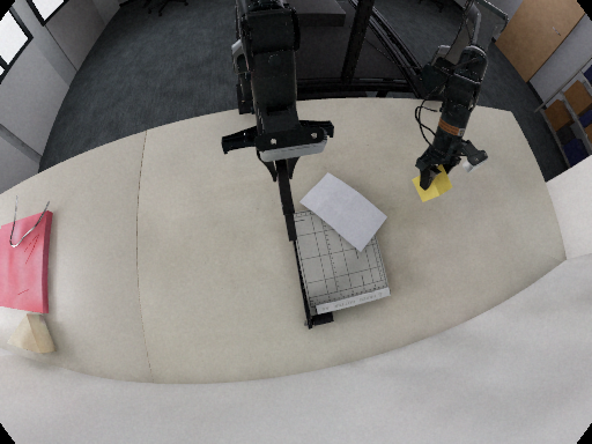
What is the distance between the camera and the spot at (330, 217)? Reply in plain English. 52.2 cm.
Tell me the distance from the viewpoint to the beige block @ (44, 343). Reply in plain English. Around 38.4 cm.
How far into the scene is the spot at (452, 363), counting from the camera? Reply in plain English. 34.0 cm from the camera.
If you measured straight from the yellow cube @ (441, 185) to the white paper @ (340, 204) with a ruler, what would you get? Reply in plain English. About 23.4 cm.
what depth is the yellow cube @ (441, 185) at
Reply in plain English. Maybe 47.6 cm.
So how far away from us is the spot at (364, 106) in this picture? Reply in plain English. Roughly 66.7 cm from the viewpoint.
